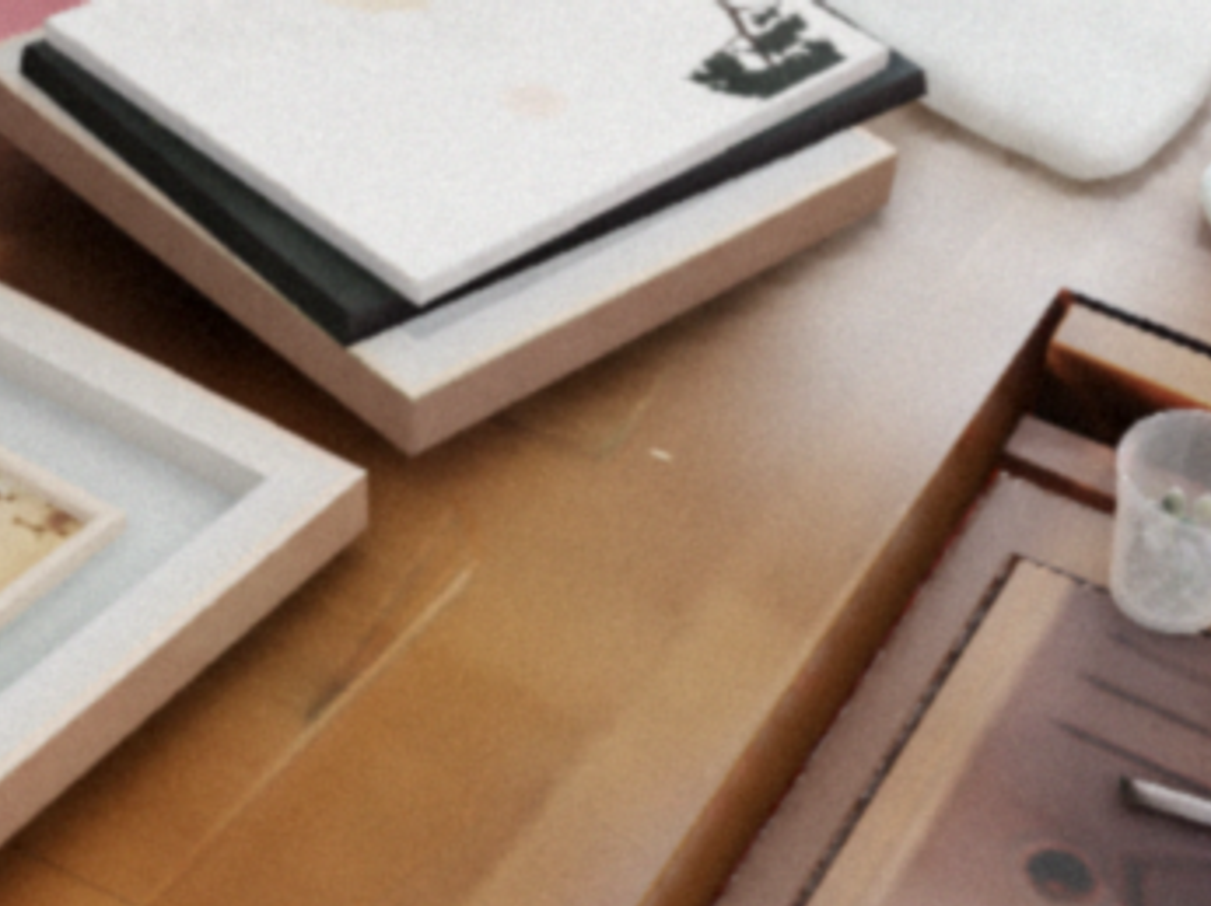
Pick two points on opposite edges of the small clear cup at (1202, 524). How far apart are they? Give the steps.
Actual size ≈ 8.2 cm
Endpoints: (1196, 632), (1209, 413)
Apparent size = √((1209 − 1196)² + (632 − 413)²) = 219 px
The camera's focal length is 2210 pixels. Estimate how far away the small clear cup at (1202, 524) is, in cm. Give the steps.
Distance = focal length × actual size ÷ apparent size = 2210 × 8.2 ÷ 219 = 82.7 cm
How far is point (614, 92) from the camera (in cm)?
85.1
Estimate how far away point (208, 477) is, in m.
0.74
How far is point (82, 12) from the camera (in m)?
0.83
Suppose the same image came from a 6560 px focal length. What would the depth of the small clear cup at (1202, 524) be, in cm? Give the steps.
Distance = focal length × actual size ÷ apparent size = 6560 × 8.2 ÷ 219 = 245.6 cm
